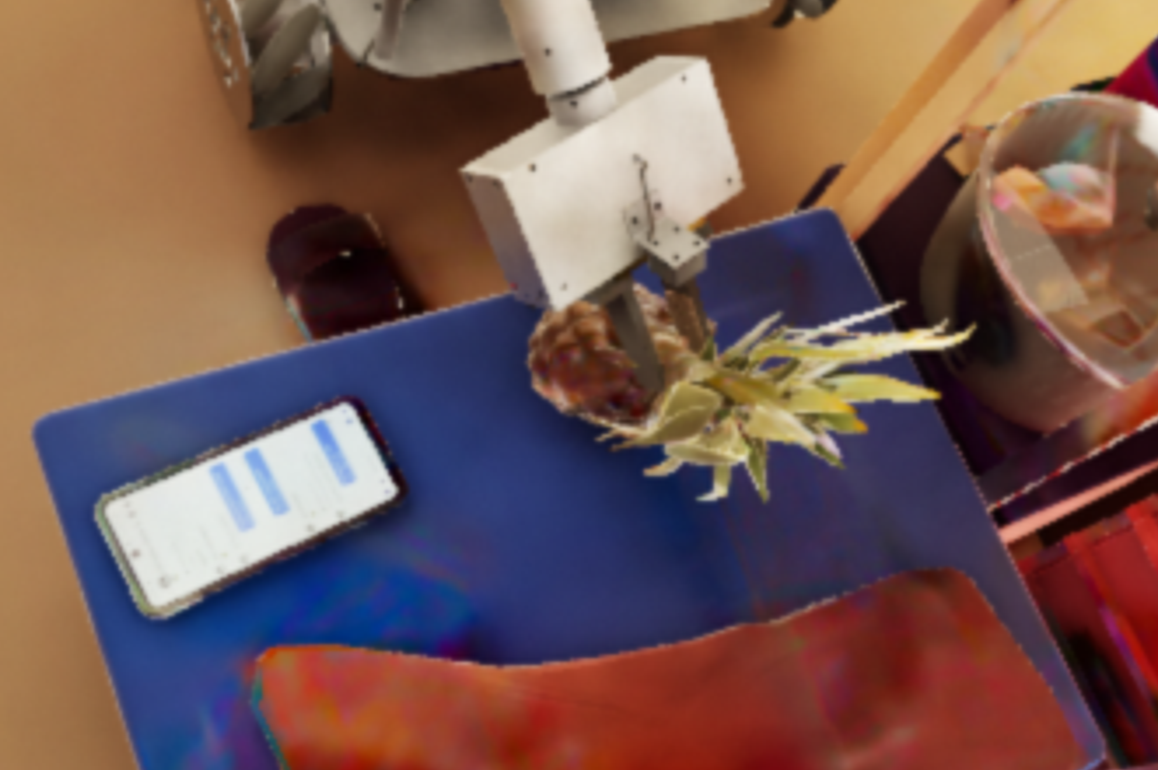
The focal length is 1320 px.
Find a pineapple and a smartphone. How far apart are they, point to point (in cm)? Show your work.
Pineapple: at (802, 390), depth ~ 72.4 cm
Smartphone: at (334, 467), depth ~ 82.4 cm
Difference in the image plane ~ 28.8 cm
Depth difference = 82.4 - 72.4 = 10.0 cm
Straight-line distance = sqrt(difference in the image plane**2 + depth difference**2) = sqrt(28.8**2 + 10.0**2) = 30.5 cm
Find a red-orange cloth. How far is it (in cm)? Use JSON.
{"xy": [701, 743], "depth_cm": 81.1}
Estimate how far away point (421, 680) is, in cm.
78.5
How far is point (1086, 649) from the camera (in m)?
1.016
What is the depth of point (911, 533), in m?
0.953
